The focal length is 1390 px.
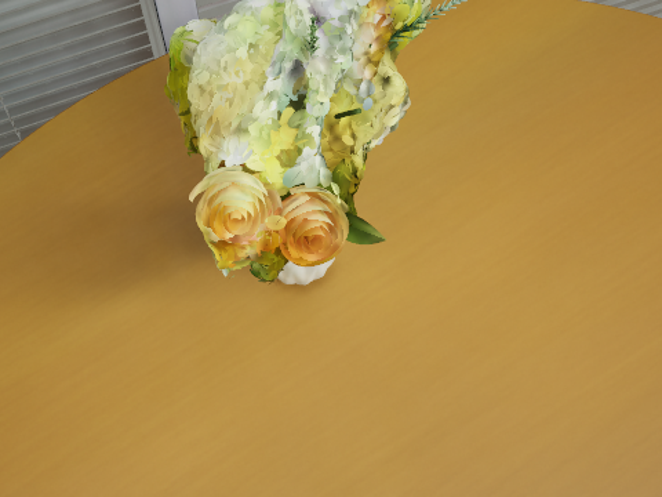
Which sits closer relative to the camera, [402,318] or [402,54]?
[402,318]

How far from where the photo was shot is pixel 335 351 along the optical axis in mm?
1006

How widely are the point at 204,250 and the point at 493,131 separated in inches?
9.42

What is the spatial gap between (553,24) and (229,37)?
44.5 centimetres

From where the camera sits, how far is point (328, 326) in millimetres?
1013

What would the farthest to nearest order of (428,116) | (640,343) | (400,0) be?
(428,116) → (640,343) → (400,0)

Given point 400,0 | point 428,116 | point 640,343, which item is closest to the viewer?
point 400,0

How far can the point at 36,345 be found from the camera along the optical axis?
101.0cm

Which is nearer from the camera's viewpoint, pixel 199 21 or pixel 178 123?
pixel 199 21

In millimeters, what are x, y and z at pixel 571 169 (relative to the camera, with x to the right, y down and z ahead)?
(182, -60, 1056)

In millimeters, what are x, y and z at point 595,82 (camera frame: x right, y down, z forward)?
(205, -129, 1084)

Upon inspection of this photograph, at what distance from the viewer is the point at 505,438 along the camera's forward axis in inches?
38.60

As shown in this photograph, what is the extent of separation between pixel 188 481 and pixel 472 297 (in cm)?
24.5

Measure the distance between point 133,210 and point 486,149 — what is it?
273mm

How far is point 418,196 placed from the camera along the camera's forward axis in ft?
3.444

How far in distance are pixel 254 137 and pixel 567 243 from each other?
1.285ft

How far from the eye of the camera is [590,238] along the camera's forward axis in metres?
1.035

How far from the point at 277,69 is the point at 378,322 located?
0.335m

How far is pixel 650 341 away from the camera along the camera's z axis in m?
1.005

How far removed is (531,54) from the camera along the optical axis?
1.093 metres

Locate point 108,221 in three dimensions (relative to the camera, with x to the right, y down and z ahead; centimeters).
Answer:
(-16.8, -2.0, 104.6)

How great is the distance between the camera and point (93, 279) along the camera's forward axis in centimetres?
102.8

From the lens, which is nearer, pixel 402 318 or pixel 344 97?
pixel 344 97
